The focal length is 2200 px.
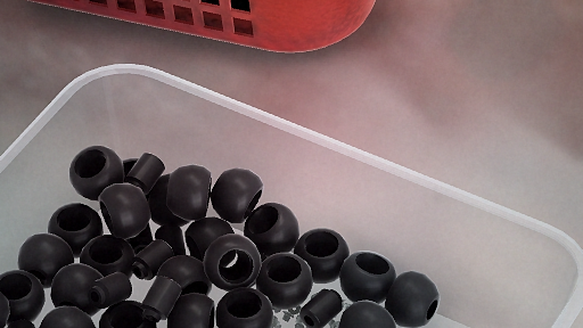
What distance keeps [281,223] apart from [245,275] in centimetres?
2.3

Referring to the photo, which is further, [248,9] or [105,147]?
[248,9]

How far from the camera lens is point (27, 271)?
69.0 centimetres

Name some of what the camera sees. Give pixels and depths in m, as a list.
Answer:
- small black cylinder (313,312): 0.672 m
- black ring (91,175): 0.711 m

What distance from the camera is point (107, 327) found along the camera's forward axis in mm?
668

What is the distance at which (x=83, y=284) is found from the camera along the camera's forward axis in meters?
0.677

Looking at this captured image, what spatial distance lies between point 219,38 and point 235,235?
117mm

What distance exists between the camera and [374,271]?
0.690m

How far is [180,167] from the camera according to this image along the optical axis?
0.692m

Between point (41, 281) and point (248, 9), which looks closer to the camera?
point (41, 281)

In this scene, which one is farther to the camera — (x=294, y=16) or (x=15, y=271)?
(x=294, y=16)

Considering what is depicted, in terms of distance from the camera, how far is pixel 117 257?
699 mm

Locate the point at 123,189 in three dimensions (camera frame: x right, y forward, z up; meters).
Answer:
(-0.053, 0.691, -0.008)

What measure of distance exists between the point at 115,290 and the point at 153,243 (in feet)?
0.084

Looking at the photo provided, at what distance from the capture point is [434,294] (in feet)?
2.212

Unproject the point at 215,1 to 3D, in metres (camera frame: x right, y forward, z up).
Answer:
(-0.027, 0.776, 0.057)

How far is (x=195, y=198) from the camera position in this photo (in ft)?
2.250
